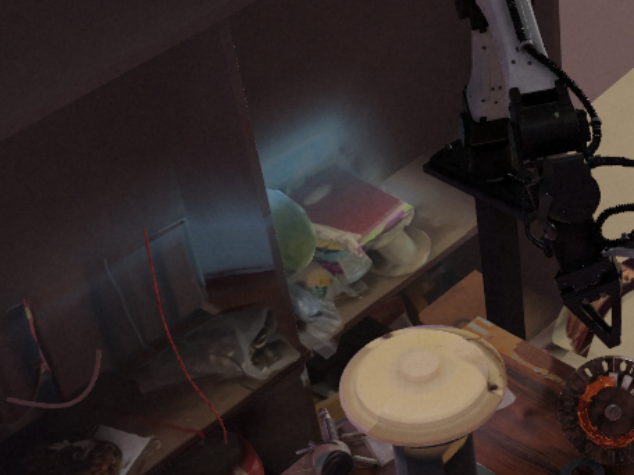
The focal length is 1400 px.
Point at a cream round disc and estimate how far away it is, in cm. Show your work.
Location: (376, 390)
Edge pixels: (339, 396), (505, 375)
Apparent span = √((505 − 339)² + (396 − 375)²) = 167 px
True span ≈ 17.5 cm
Distance from the camera = focal length × true span ÷ apparent span = 1400 × 17.5 ÷ 167 = 146.7 cm
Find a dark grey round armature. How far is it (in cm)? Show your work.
Location: (619, 420)
Edge pixels: (614, 355), (614, 465)
Apparent span = 465 − 355 = 110 px
True span ≈ 13.0 cm
Distance from the camera = focal length × true span ÷ apparent span = 1400 × 13.0 ÷ 110 = 165.5 cm
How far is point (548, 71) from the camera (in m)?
1.562
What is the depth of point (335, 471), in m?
1.620
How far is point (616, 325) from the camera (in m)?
1.569
